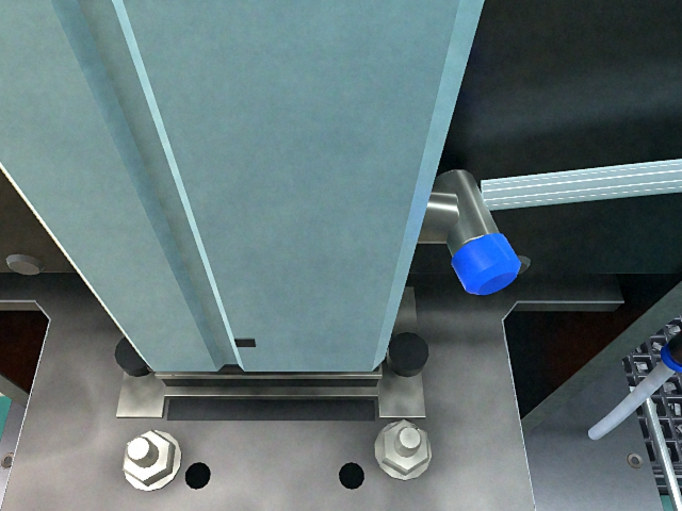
> What's the depth to point <183, 272>? [inches] Digits only.
4
> What's the depth to point <679, 506>? [inches] Digits only.
12
> What's the depth to point <668, 94>? [inches] Digits only.
4
> What's the depth to point <499, 483>? [inches] Digits only.
6
